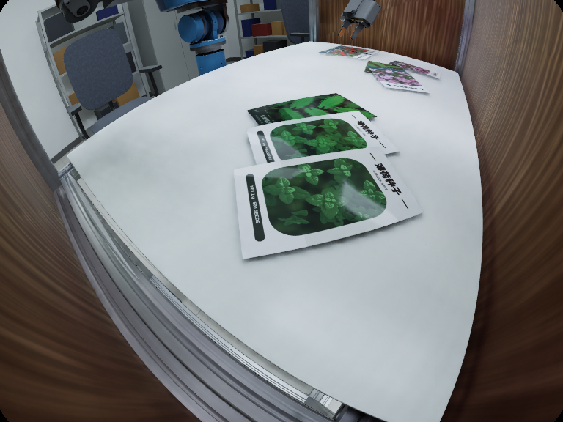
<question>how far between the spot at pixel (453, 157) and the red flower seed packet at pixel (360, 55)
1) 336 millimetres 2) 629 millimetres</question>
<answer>2</answer>
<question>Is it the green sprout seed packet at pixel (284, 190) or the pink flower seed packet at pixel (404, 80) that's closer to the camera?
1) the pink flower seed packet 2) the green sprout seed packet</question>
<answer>2</answer>
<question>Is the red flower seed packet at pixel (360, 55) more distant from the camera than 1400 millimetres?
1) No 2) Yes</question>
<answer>1</answer>
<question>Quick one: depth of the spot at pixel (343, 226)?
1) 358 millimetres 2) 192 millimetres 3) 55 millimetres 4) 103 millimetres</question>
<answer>2</answer>
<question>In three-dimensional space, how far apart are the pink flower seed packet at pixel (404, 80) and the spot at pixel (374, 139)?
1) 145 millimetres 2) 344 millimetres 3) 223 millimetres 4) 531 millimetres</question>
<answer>2</answer>
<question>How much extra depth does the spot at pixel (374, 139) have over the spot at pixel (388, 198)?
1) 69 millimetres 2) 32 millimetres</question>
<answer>1</answer>
